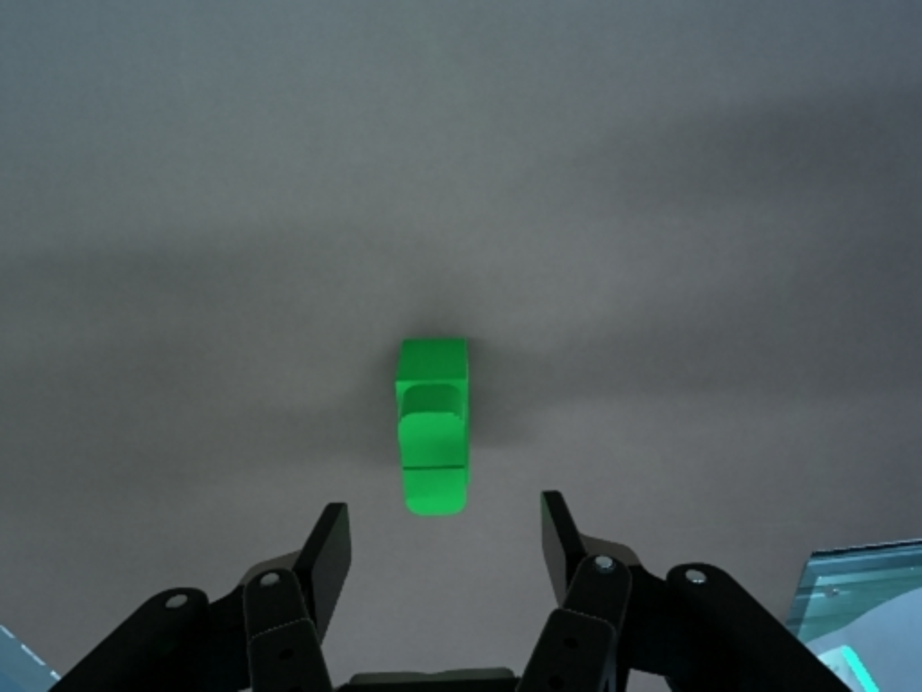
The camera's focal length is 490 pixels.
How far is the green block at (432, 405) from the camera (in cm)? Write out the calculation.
Physical size ≈ 8.1 cm
Opposite edges: (431, 339), (434, 515)
Size in pixels = sqrt((434 - 431)^2 + (515 - 339)^2) = 176 px
Distance = focal length * physical size / size in pixels = 490 * 8.1 / 176 = 22.6 cm
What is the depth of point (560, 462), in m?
0.284
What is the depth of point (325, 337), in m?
0.240
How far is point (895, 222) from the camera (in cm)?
21.5
